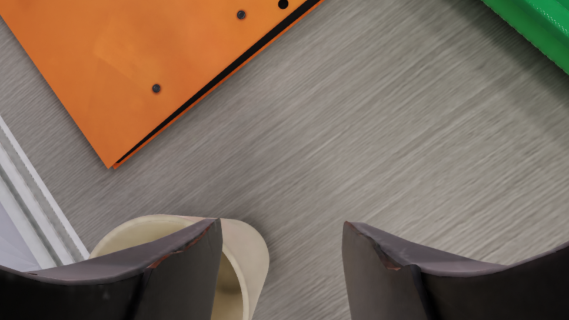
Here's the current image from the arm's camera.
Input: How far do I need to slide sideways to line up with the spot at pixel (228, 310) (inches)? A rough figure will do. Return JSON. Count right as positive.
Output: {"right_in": -2}
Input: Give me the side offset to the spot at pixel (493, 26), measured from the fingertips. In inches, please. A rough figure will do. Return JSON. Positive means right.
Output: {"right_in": 6}
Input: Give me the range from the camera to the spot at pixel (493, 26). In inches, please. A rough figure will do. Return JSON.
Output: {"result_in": 12}
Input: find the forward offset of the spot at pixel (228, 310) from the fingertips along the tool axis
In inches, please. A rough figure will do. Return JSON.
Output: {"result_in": 3}
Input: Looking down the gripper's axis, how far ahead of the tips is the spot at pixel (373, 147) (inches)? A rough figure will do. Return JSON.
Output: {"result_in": 7}
